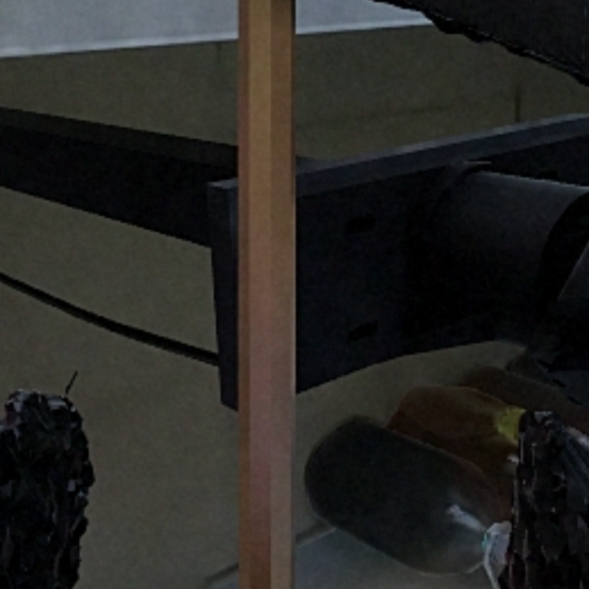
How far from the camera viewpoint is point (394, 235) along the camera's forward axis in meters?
0.37

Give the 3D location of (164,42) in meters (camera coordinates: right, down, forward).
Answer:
(-0.040, -0.078, 0.310)

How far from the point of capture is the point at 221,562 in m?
1.42

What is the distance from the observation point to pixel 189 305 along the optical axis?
1.29m

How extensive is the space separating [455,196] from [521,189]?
0.03 meters

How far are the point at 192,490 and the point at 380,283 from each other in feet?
3.40

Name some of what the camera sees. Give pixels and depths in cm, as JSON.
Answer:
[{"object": "chopstick", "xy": [274, 446], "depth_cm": 13.2}]

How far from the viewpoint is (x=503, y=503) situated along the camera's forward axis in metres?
1.44

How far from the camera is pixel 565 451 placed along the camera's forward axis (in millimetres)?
89

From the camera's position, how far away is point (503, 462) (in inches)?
56.63

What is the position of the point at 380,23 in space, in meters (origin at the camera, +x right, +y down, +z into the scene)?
(0.032, -0.099, 0.367)

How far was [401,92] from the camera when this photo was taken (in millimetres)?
1461

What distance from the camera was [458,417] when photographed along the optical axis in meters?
1.48
